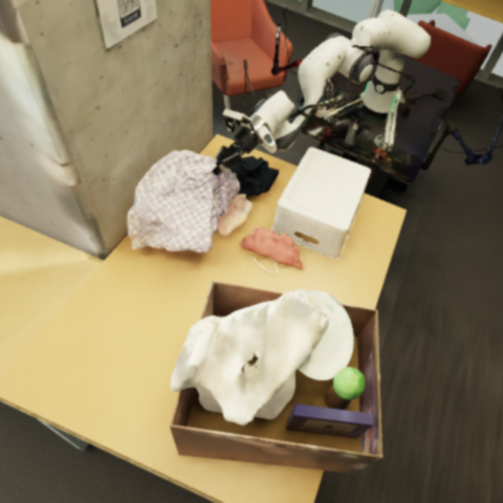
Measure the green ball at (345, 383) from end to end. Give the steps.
True size ≈ 7.5 cm
Edges: (333, 383), (364, 383)
Apparent size = 364 − 333 = 31 px
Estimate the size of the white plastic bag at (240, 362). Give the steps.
True size ≈ 32.1 cm
Edges: (216, 411), (273, 300)
Apparent size = √((273 − 216)² + (411 − 300)²) = 125 px
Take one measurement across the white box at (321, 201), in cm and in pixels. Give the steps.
True size ≈ 28.0 cm
Edges: (285, 187), (356, 215)
Apparent size = √((356 − 285)² + (215 − 187)²) = 76 px
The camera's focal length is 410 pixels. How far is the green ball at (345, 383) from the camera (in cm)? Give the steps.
Depth = focal length × true size ÷ apparent size = 410 × 7.5 ÷ 31 = 99.2 cm
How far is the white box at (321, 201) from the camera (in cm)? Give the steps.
Depth = focal length × true size ÷ apparent size = 410 × 28.0 ÷ 76 = 151.1 cm
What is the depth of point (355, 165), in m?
1.650
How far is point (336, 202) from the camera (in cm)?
152.0
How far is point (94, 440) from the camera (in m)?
1.073
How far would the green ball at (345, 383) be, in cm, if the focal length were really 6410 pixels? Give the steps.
Depth = focal length × true size ÷ apparent size = 6410 × 7.5 ÷ 31 = 1550.8 cm
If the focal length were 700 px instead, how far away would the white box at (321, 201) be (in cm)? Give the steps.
Depth = focal length × true size ÷ apparent size = 700 × 28.0 ÷ 76 = 257.9 cm
